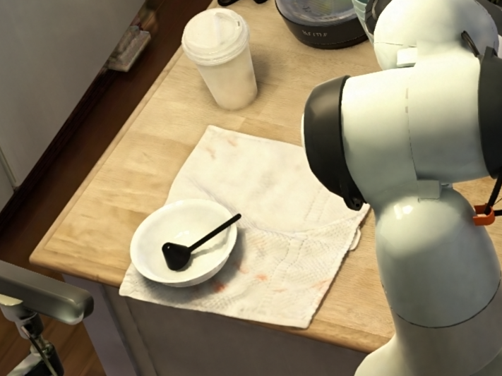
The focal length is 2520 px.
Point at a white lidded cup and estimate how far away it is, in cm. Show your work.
Location: (231, 88)
Opposite edges: (209, 88), (254, 71)
Span in pixels = √((254 - 209)² + (88 - 71)²) = 48 px
Real span ≈ 6.4 cm
Depth = focal length · real span / span in pixels = 2520 · 6.4 / 48 = 336.0 cm
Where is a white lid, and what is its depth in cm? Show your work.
Location: (230, 37)
Opposite edges: (183, 47), (247, 25)
Span in pixels = √((247 - 183)² + (47 - 25)²) = 68 px
Real span ≈ 8.9 cm
Depth = focal length · real span / span in pixels = 2520 · 8.9 / 68 = 329.8 cm
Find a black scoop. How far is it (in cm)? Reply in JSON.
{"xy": [173, 254], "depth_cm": 314.3}
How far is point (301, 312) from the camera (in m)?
3.064
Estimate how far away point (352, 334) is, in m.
3.027
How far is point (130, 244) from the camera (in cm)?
316.2
